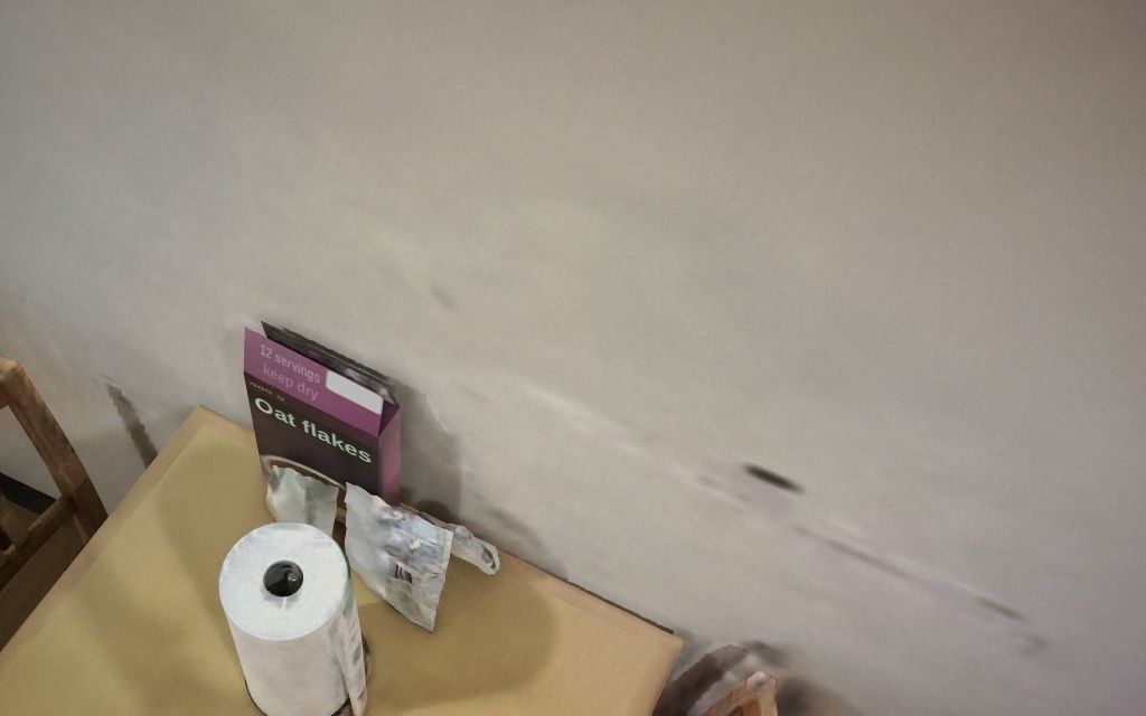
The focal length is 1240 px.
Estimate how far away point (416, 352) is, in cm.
142.3
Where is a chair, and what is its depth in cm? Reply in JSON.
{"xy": [59, 467], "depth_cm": 180.5}
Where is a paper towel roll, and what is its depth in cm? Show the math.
Pixel: (272, 634)
Edges: (231, 633), (357, 612)
Size in pixels = sqrt((357 - 231)^2 + (633 - 612)^2) = 128 px
True size: about 14.0 cm
Distance from the camera = focal length * true size / size in pixels = 1240 * 14.0 / 128 = 135.6 cm
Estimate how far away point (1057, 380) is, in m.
1.038
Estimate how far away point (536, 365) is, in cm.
134.1
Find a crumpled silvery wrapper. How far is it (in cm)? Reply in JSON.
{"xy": [410, 570], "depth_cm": 155.9}
